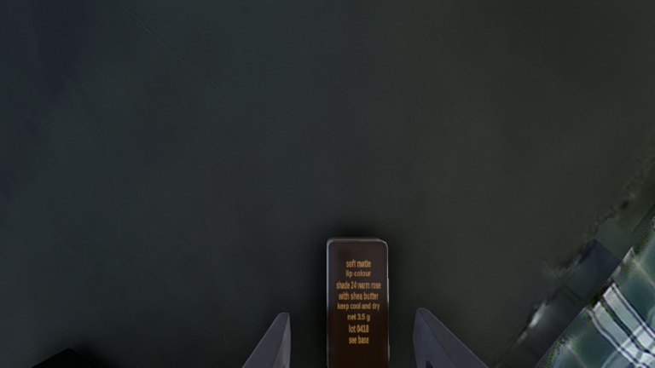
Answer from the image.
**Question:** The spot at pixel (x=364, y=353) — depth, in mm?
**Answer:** Maybe 107 millimetres.

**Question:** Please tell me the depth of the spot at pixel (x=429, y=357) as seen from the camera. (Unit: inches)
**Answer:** 3.9 inches.

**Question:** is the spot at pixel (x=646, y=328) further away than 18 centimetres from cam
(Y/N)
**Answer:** N

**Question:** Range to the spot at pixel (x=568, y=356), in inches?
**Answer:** 4.8 inches from the camera.

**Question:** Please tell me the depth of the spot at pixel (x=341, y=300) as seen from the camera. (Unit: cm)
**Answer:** It's roughly 10.8 centimetres from the lens.

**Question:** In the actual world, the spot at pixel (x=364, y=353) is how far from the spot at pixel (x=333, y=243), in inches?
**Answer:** Just about 1.4 inches.

